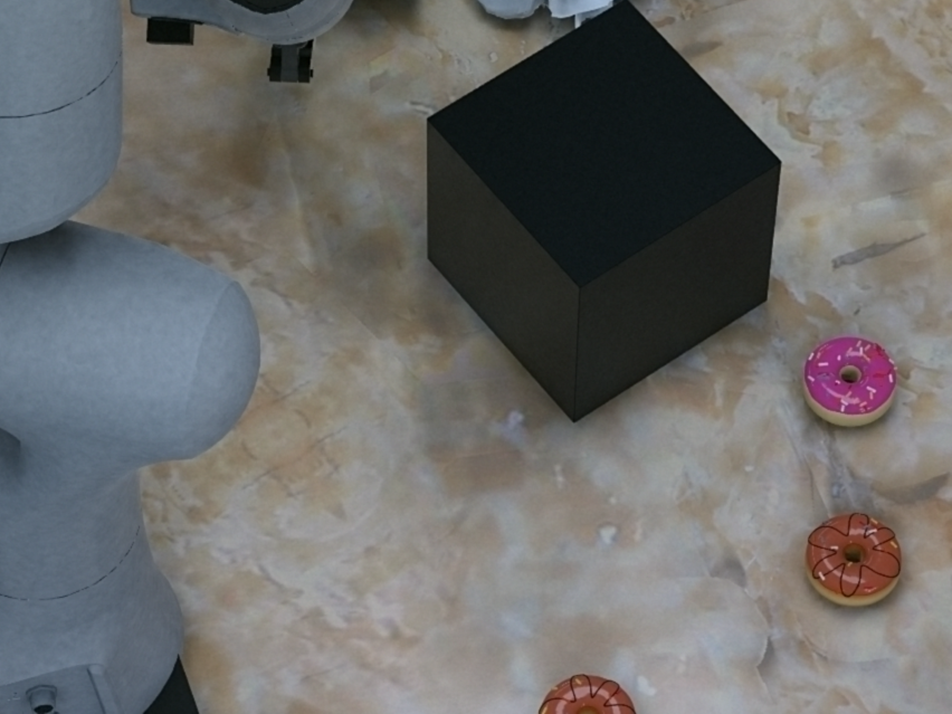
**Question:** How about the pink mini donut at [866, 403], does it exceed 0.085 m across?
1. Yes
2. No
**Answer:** 2

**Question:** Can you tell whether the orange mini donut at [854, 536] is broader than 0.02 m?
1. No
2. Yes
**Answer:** 2

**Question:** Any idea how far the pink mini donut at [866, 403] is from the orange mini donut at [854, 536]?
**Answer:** 0.1 m

